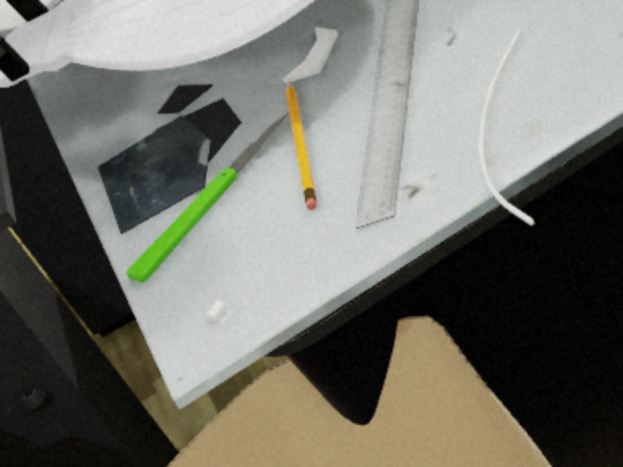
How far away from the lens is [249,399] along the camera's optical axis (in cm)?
168.3

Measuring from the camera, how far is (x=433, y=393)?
1.67 metres

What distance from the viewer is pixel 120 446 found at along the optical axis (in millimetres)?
1741

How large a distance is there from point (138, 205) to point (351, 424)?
233mm

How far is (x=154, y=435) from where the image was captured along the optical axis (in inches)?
73.60

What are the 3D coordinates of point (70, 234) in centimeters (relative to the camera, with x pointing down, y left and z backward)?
(0.1, 26.2, -241.3)

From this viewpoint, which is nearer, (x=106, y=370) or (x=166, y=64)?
(x=166, y=64)

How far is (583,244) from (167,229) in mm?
311

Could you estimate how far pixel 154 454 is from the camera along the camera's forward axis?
1831 mm

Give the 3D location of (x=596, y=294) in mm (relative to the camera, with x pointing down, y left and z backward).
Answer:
(46, -217, -1694)

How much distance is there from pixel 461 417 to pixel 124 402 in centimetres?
30.9

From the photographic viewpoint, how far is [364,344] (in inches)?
64.64

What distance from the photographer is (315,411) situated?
5.541ft

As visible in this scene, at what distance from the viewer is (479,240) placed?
162.7 cm

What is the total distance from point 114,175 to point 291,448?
0.845 ft

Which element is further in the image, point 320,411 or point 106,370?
point 106,370

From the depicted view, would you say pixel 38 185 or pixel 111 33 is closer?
pixel 111 33
